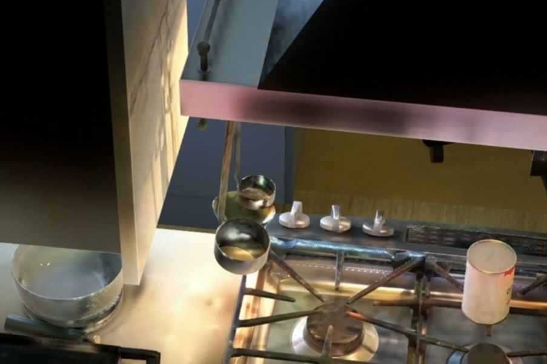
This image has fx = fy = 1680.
Could a parallel gripper set to 0.12m close around the can located at (498, 281)? Yes or no?
=> Yes
Figure out whether the range knob located at (334, 223) or the steel ladle located at (228, 247) is nearer the camera.
=> The steel ladle
Give me the range from the camera to the small hanging ladle located at (251, 195). (in m)
=> 2.3m
